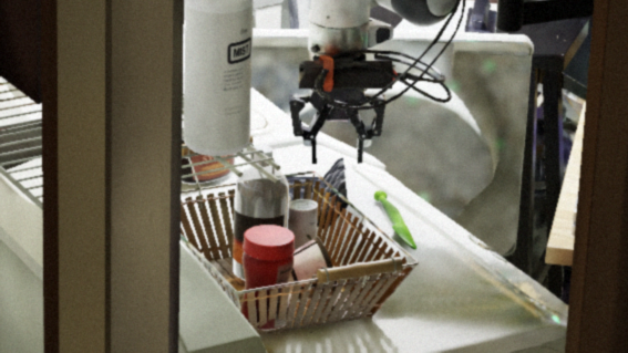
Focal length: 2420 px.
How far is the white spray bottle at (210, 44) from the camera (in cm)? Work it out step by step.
True size ≈ 8.0 cm
Edge pixels: (184, 43), (252, 47)
Apparent size = √((252 − 184)² + (47 − 43)²) = 68 px
Depth = focal length × true size / apparent size = 2420 × 8.0 / 68 = 284.7 cm
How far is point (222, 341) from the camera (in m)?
2.96
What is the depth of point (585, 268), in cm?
163.2
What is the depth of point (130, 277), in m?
2.44
